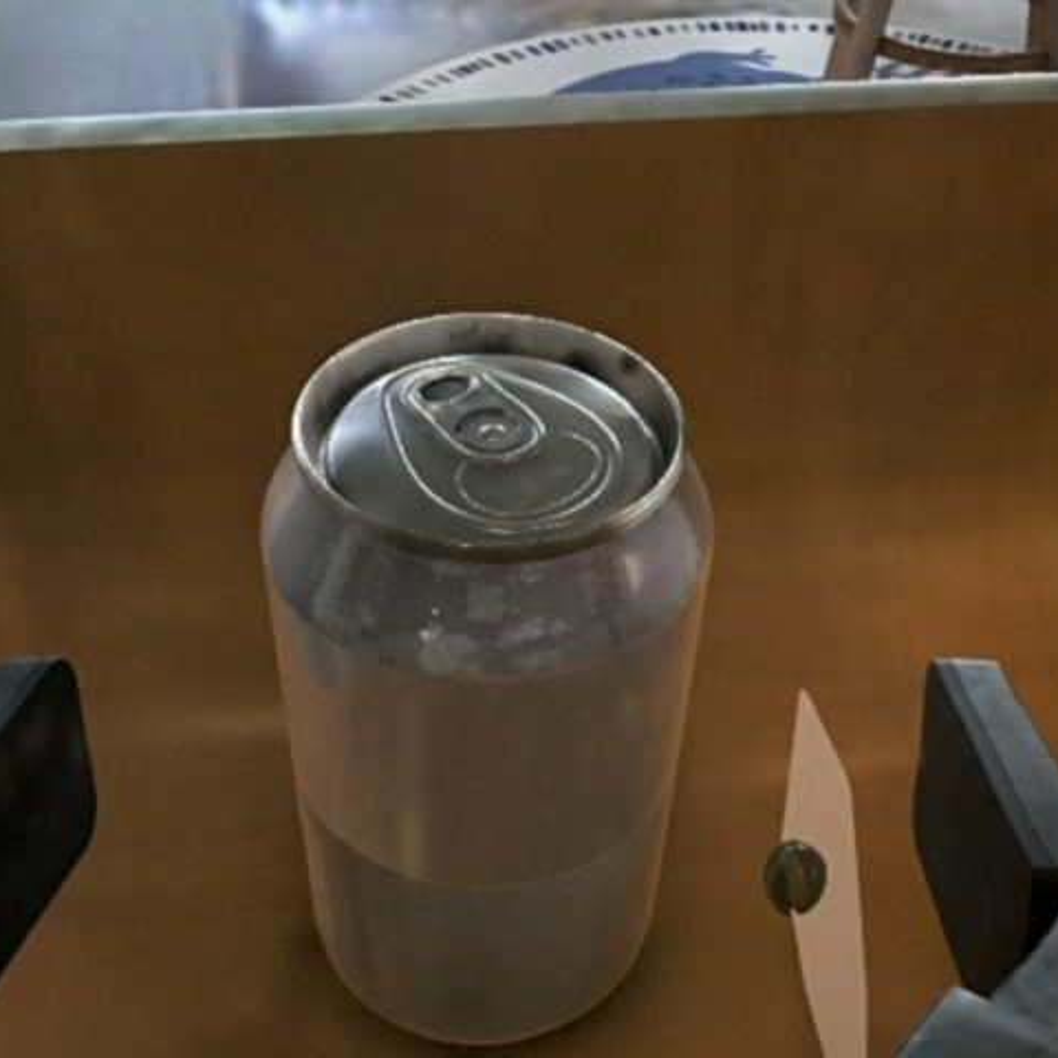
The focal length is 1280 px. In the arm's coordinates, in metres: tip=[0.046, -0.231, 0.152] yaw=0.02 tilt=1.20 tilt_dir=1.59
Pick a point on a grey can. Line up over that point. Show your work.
Grey can: at (461, 622)
Spot straight below the gripper: below the image
Offset right in the image ≈ -0.008 m
Offset up in the image ≈ 0.015 m
Image right, in the arm's axes = (cos(yaw), sin(yaw)) = (cos(0.02), sin(0.02)) = (1.000, 0.020)
Image up, in the arm's axes = (-sin(yaw), cos(yaw)) = (-0.020, 1.000)
Move = offset right × image right + offset up × image up = -0.008 × (1.000, 0.020) + 0.015 × (-0.020, 1.000) = (-0.008, 0.015) m
New position = tip + move = (0.046, -0.231) + (-0.008, 0.015) = (0.038, -0.216) m
Length of the move = √((-0.008)² + 0.015²) = 0.017 m
Already lined up (within 0.02 m)? 0.017 < 0.02, so yes
